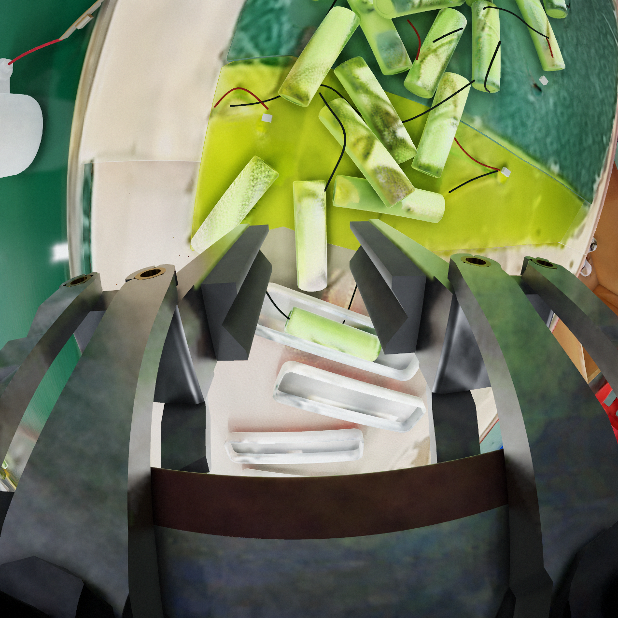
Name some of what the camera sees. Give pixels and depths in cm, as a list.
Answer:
- green battery (422, 72): 9.8 cm

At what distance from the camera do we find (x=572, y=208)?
13.5 cm

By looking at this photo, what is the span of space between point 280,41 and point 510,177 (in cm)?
13.8

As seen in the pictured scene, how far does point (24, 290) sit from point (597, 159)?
0.433 m

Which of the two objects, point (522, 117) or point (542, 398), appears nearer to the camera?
point (542, 398)

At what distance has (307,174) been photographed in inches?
5.30

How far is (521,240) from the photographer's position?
14.7 cm

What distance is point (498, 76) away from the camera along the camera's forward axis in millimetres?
94

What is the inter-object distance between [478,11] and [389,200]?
0.391 ft

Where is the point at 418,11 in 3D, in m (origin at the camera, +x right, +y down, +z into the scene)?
(0.048, -0.131, 0.081)

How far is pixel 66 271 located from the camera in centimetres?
16.4

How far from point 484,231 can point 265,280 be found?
12.4 cm

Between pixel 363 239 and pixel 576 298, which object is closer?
pixel 576 298

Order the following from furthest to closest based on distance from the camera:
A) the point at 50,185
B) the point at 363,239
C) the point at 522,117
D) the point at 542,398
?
the point at 50,185
the point at 522,117
the point at 363,239
the point at 542,398

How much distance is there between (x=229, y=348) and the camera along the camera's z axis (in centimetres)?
6.7

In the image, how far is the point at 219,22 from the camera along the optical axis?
0.319 ft

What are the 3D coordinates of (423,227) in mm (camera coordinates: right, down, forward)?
(59, -42, 146)

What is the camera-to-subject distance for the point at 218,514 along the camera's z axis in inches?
0.67
